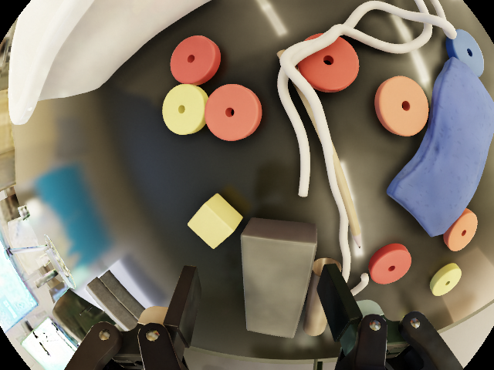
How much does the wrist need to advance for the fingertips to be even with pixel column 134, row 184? 89 mm
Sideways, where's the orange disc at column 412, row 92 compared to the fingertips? 90 mm right
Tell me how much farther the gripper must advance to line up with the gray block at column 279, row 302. 18 mm
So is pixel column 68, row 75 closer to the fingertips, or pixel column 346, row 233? Pixel column 346, row 233
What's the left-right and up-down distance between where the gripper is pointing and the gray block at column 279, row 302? 19 mm right / 54 mm down
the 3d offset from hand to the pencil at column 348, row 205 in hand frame 59 mm right / 28 mm up / 25 mm forward
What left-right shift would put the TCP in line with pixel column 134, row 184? 122 mm left
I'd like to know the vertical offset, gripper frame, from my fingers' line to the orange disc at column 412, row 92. 105 mm up
